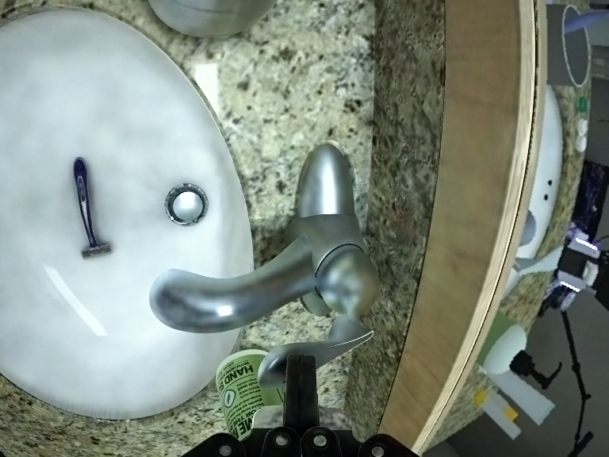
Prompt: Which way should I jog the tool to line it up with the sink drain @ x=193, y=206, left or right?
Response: left

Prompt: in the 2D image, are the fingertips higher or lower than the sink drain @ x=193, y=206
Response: lower

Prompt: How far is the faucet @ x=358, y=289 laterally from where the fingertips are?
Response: 35 mm right

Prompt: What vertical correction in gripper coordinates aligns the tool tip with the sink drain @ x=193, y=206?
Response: 13 mm down

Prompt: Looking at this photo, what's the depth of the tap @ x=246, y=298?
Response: 172 mm

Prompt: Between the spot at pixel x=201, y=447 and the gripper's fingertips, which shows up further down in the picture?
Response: the spot at pixel x=201, y=447

